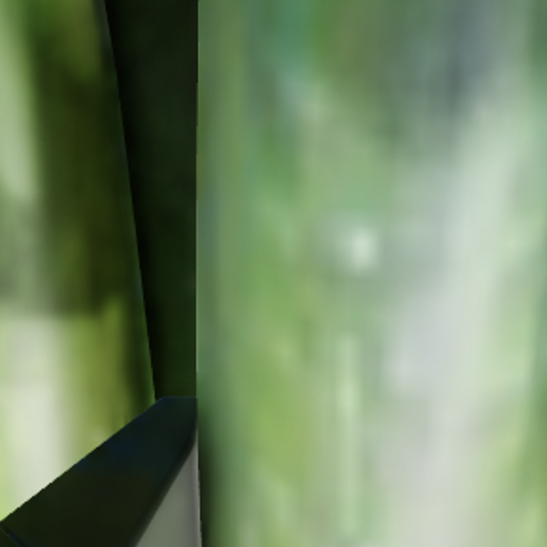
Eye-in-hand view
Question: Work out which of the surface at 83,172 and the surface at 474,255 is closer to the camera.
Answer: Of the surface at 474,255 and the surface at 83,172, the one nearer the lens is the surface at 474,255.

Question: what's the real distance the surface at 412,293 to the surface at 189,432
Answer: A straight line from the surface at 412,293 to the surface at 189,432 would be 1.1 inches long.

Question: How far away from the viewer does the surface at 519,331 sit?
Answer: Seen from the camera, the surface at 519,331 lies at a depth of 3.3 inches.

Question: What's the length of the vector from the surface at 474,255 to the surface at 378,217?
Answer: The segment joining the surface at 474,255 and the surface at 378,217 has a length of 0.3 inches.

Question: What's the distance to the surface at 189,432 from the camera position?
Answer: The surface at 189,432 lies at roughly 3.8 inches from the camera.

